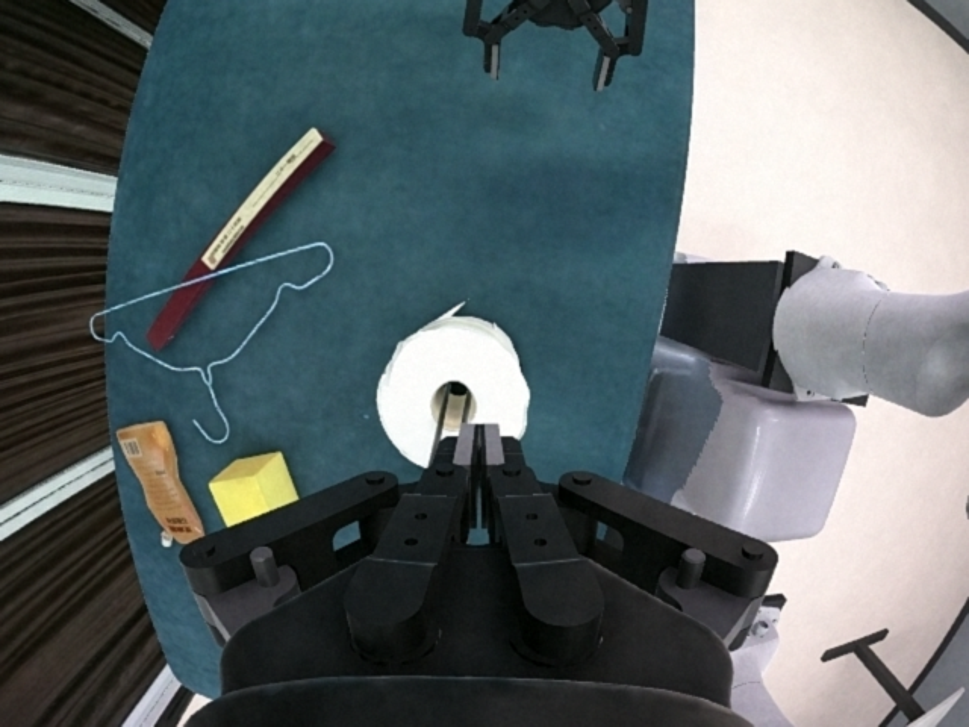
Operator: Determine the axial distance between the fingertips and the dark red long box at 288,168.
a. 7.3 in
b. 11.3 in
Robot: b.
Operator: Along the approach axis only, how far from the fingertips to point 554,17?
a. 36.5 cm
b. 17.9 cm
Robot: b.
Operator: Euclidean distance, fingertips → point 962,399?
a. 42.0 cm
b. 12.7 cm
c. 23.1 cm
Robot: a.
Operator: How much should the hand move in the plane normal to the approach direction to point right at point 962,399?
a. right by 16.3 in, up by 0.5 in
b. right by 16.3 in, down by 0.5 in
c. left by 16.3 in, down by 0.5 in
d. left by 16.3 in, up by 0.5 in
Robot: b.
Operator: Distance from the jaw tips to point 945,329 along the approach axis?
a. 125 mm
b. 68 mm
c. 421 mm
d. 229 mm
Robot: b.
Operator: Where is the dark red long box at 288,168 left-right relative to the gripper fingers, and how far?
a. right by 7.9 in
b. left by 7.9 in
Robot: b.
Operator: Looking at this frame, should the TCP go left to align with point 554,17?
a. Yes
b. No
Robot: b.
